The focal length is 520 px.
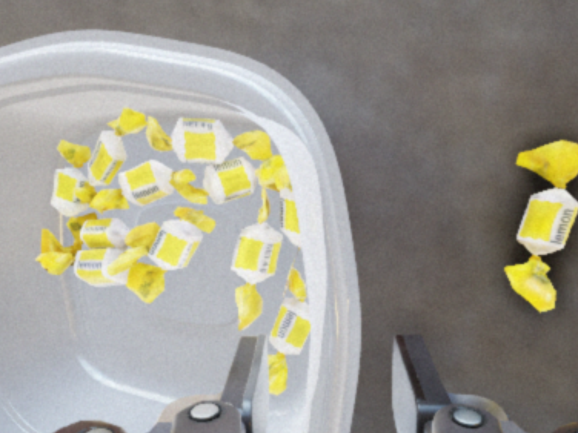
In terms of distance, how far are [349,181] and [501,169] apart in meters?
0.056

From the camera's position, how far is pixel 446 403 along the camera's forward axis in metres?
0.100

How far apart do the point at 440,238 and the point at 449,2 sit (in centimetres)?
8.4

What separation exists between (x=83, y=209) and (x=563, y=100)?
200mm

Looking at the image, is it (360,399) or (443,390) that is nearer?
(443,390)

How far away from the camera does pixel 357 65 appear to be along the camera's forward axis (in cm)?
19.0

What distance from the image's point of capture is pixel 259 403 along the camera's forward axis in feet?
0.369

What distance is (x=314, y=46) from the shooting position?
0.637 ft

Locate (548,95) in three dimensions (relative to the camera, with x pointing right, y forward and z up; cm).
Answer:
(8.7, 16.9, 4.1)

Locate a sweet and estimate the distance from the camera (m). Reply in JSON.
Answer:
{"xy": [185, 142], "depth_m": 0.208}

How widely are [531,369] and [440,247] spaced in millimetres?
56

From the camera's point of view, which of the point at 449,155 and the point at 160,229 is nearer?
the point at 449,155

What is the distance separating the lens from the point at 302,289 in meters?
0.200

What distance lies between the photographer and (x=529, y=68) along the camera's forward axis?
0.556 ft

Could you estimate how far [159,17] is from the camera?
21.5 cm

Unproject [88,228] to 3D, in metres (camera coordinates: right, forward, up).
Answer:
(-0.087, 0.230, -0.005)

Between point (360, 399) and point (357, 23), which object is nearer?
point (357, 23)

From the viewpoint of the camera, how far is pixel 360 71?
190mm
